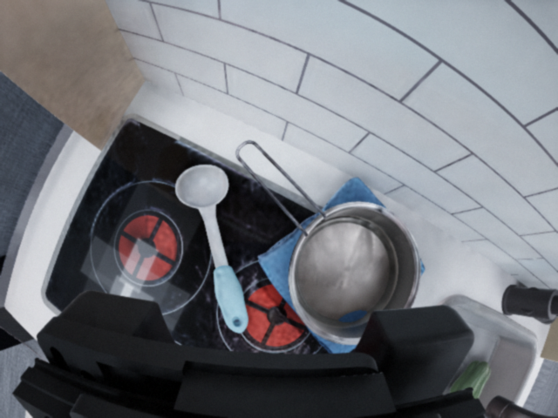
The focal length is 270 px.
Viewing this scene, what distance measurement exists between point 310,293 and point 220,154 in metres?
0.131

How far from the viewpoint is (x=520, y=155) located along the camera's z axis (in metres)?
0.097

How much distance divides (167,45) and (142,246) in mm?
150

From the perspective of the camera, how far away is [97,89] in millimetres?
163

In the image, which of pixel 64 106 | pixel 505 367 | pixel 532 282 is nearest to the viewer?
pixel 64 106

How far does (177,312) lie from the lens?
19.1 centimetres

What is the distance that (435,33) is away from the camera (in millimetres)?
73

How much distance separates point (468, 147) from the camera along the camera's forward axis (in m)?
0.117

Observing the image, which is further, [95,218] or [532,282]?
[532,282]

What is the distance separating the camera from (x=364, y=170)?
20.4 cm

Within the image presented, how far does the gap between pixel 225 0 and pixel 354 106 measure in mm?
87

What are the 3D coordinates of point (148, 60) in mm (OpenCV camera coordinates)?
(-105, -120, 182)

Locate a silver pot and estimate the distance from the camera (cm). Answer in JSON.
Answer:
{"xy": [377, 265], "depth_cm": 20.6}

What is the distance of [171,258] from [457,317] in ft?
0.637

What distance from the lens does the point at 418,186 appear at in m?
0.184

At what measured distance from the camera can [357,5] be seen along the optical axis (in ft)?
0.259

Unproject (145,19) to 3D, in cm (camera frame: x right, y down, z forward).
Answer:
(-8.5, -12.1, 13.1)

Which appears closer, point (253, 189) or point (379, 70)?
point (379, 70)
